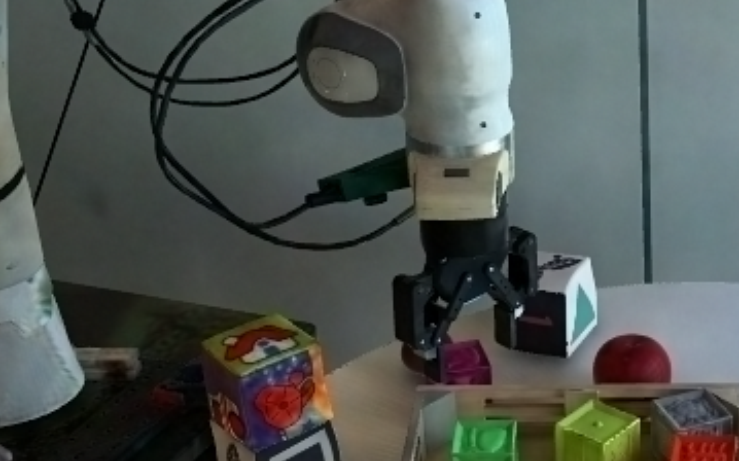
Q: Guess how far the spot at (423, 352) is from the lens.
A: 1.23 m
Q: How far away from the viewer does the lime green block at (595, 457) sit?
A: 1.25 m
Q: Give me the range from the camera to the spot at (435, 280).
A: 1.21 m
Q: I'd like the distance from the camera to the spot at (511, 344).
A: 1.29 m
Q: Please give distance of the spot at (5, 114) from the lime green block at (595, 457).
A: 0.61 m
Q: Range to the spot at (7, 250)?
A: 1.42 m
